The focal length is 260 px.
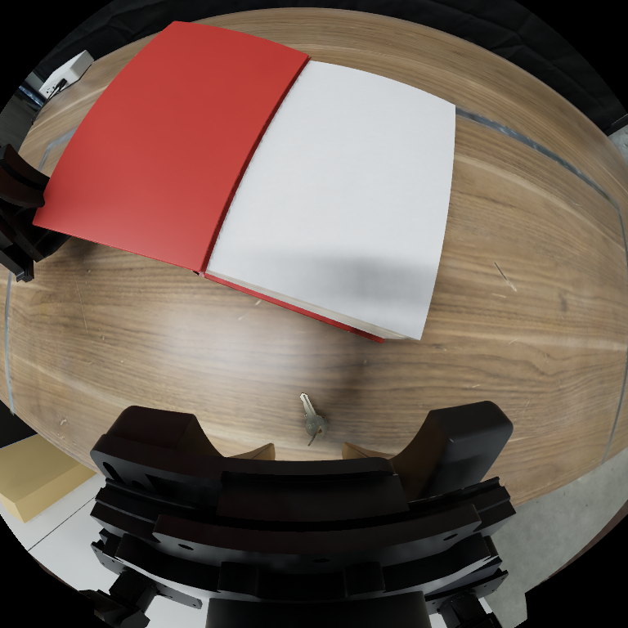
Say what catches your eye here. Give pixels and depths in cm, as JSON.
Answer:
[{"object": "key", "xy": [321, 423], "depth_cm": 18.9}, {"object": "notebook", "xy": [330, 197], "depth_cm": 15.9}]

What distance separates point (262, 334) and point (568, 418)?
382mm

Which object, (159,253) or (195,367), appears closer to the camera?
(159,253)

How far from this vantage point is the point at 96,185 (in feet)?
0.381

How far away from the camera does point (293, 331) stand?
19.3 cm

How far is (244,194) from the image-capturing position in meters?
0.159

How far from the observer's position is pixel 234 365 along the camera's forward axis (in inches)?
7.57

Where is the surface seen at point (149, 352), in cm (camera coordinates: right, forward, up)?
(-14.5, 19.2, -3.4)

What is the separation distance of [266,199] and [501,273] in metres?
0.215

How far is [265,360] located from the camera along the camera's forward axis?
0.632ft

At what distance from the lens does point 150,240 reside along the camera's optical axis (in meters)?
0.138

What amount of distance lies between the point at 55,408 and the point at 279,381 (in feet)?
1.016

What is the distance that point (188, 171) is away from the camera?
0.463 ft

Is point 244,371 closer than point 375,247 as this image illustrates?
No

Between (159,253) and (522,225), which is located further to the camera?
(522,225)

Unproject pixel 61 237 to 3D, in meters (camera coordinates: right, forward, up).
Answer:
(-0.222, 0.140, 0.067)

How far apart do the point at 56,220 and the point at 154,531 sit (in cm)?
20.4

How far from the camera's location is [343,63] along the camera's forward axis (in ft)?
0.656
